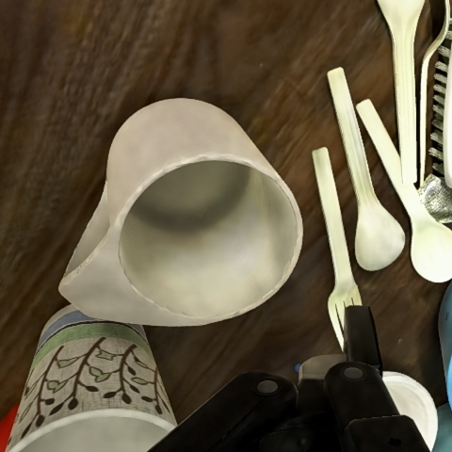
Operator: Confirm or deny: the white cup at (x=204, y=220) is wider than 23 cm.
Robot: no
Operator: Please tell me whether the cream spoon at (x=403, y=19) or the spoon at (x=383, y=234) is farther from the camera.
Robot: the spoon
Operator: What's the range from the camera to the white cup at (x=204, y=220) in cm?
Robot: 34.1 cm
